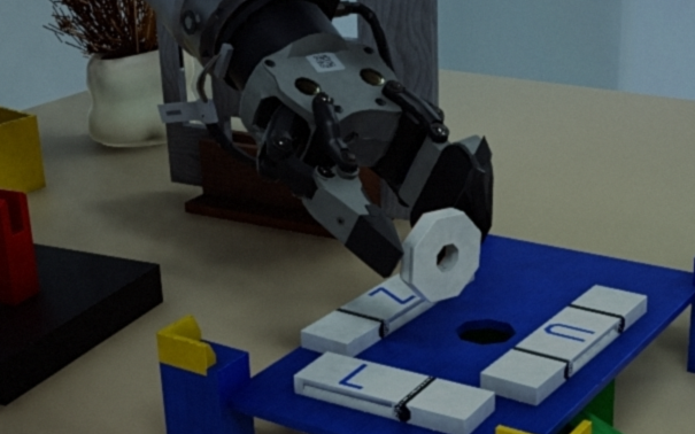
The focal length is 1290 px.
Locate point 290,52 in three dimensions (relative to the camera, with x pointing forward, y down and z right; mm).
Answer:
(622, -79, -28)

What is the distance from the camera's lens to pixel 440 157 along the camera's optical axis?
609 millimetres

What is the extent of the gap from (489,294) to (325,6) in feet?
0.562

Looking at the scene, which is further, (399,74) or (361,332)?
(399,74)

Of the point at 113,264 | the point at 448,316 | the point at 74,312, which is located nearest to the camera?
the point at 448,316

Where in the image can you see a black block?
(5, 297)

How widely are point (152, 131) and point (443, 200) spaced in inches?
22.30

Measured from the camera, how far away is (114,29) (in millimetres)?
1119

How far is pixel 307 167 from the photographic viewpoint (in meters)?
0.589

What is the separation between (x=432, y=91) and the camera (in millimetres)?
867

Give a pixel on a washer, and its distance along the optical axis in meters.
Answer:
(416, 247), 0.565 meters

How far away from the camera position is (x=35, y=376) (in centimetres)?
70.4

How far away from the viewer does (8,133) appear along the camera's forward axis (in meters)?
1.003

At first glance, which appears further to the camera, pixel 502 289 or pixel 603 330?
pixel 502 289

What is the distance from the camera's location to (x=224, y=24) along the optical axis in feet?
2.101

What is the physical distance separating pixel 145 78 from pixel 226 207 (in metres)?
0.215

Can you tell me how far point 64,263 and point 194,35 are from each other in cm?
22.2

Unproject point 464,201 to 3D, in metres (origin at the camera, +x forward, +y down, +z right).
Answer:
(0.597, -0.007, 0.054)

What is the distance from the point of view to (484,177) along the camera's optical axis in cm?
58.4
